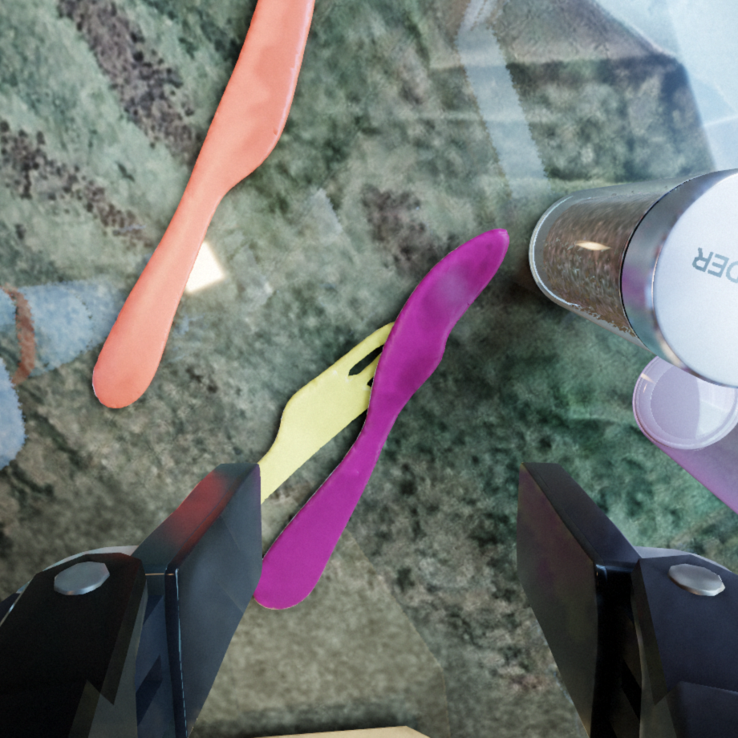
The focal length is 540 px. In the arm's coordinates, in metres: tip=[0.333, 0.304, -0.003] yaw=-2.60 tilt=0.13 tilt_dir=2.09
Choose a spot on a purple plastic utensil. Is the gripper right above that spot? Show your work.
Purple plastic utensil: pixel (464, 274)
Going straight down, the gripper lands at: (385, 371)
Offset right in the image ≈ 0.027 m
Offset up in the image ≈ 0.034 m
Image right, in the arm's axes = (cos(yaw), sin(yaw)) = (cos(-2.60), sin(-2.60)) = (-0.857, -0.516)
Image up, in the arm's axes = (-sin(yaw), cos(yaw)) = (0.516, -0.857)
Move = offset right × image right + offset up × image up = 0.027 × (-0.857, -0.516) + 0.034 × (0.516, -0.857) = (-0.006, -0.043) m
Target = tip + move = (0.333, 0.304) + (-0.006, -0.043) = (0.327, 0.261) m
Distance to move = √((-0.006)² + (-0.043)²) = 0.043 m
Lined up (within 0.02 m)? 0.043 ≥ 0.02, so no
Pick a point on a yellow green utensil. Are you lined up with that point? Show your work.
Yellow green utensil: pixel (342, 392)
Going straight down, the gripper lands at: (385, 371)
Offset right in the image ≈ -0.016 m
Offset up in the image ≈ -0.009 m
Image right, in the arm's axes = (cos(yaw), sin(yaw)) = (cos(-2.60), sin(-2.60)) = (-0.857, -0.516)
Image up, in the arm's axes = (-sin(yaw), cos(yaw)) = (0.516, -0.857)
Move = offset right × image right + offset up × image up = -0.016 × (-0.857, -0.516) + (-0.009) × (0.516, -0.857) = (0.009, 0.016) m
Target = tip + move = (0.333, 0.304) + (0.009, 0.016) = (0.342, 0.320) m
Distance to move = √(0.009² + 0.016²) = 0.018 m
Lined up (within 0.02 m)? 0.018 < 0.02, so yes
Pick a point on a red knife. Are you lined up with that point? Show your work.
Red knife: pixel (275, 35)
Going straight down, the gripper lands at: (385, 371)
Offset right in the image ≈ -0.036 m
Offset up in the image ≈ 0.111 m
Image right, in the arm's axes = (cos(yaw), sin(yaw)) = (cos(-2.60), sin(-2.60)) = (-0.857, -0.516)
Image up, in the arm's axes = (-sin(yaw), cos(yaw)) = (0.516, -0.857)
Move = offset right × image right + offset up × image up = -0.036 × (-0.857, -0.516) + 0.111 × (0.516, -0.857) = (0.088, -0.077) m
Target = tip + move = (0.333, 0.304) + (0.088, -0.077) = (0.421, 0.227) m
Distance to move = √(0.088² + (-0.077)²) = 0.117 m
Lined up (within 0.02 m)? 0.117 ≥ 0.02, so no
